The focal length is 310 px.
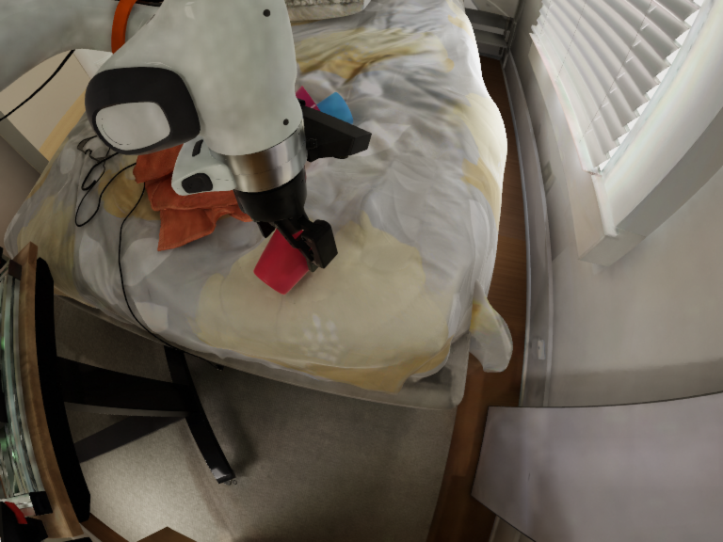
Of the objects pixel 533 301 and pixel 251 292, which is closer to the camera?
pixel 251 292

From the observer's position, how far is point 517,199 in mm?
1332

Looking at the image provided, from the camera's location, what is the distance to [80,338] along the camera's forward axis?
1.084 m

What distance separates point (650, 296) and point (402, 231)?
554 mm

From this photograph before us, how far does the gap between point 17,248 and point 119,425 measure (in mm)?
759

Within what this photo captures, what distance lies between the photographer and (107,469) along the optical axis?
0.853 m

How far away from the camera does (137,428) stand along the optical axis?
0.861 m

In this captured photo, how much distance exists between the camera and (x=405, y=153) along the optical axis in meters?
0.534

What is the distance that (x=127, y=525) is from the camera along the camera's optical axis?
753 mm

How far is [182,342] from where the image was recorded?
617mm

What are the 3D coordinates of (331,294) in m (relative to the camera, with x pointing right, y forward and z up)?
(-0.041, 0.433, -0.033)

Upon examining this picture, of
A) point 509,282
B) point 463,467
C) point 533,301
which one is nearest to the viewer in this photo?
point 463,467

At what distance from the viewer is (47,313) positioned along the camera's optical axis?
42.4cm

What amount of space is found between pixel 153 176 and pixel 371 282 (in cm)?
48.7

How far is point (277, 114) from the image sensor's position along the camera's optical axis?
20.4 centimetres

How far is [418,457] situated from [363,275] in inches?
32.28

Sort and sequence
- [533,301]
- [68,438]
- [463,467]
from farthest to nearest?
[533,301] → [463,467] → [68,438]

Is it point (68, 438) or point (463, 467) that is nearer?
point (68, 438)

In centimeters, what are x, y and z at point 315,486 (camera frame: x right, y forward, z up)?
(-15.7, 88.9, -74.3)

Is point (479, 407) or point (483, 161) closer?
point (483, 161)

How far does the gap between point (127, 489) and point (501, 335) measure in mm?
1535

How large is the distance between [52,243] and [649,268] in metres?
1.419

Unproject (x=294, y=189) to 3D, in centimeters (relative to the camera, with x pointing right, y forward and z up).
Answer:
(-6.4, 28.7, 7.8)
